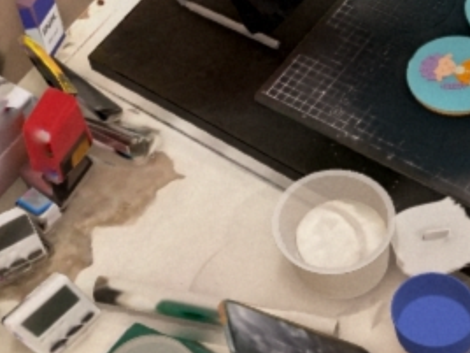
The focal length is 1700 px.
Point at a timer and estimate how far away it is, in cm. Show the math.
Location: (37, 318)
Opposite edges: (25, 343), (79, 289)
Size in the image = sqrt((79 - 25)**2 + (343 - 289)**2) = 76 px
Physical size ~ 7.4 cm
Depth = focal length * physical size / size in the image = 1700 * 7.4 / 76 = 165.5 cm
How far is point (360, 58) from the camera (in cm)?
176.7
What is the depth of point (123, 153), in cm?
177.8
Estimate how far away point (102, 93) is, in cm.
183.5
